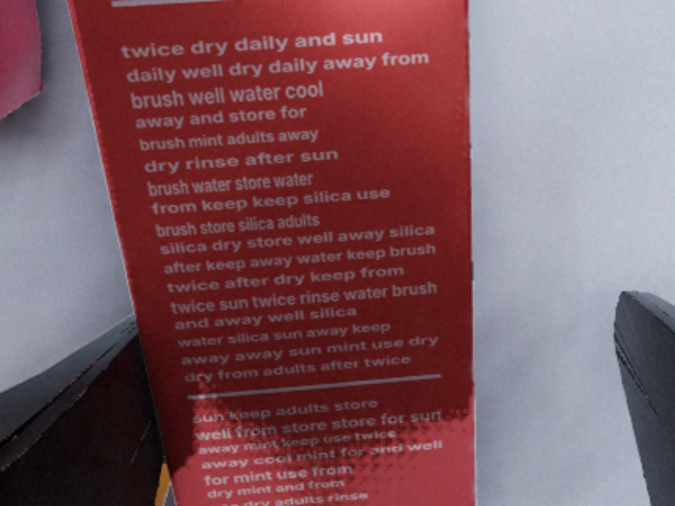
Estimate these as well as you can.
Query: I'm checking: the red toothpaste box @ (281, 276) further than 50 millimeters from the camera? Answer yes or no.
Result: Yes
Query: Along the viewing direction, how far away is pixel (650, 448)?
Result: Looks like 128 millimeters.
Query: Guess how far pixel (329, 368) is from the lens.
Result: Estimated at 132 millimeters.
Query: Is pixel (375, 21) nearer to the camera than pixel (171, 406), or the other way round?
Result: That's pixel (375, 21).
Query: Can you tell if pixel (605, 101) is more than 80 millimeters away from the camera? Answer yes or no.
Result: Yes
